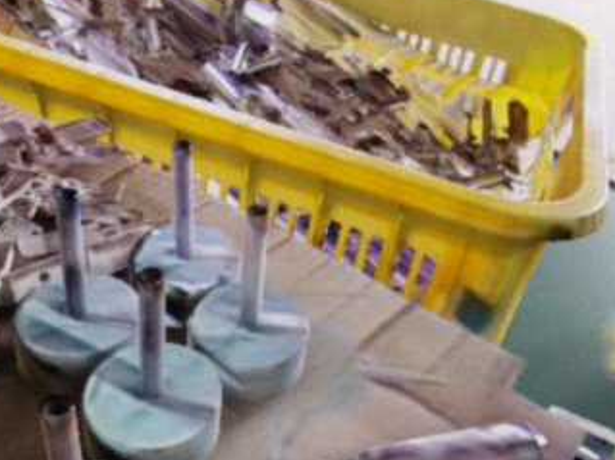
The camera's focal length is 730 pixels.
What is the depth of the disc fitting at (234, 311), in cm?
37.9
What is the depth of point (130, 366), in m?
0.330
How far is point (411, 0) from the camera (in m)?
1.026
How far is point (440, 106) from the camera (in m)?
1.018
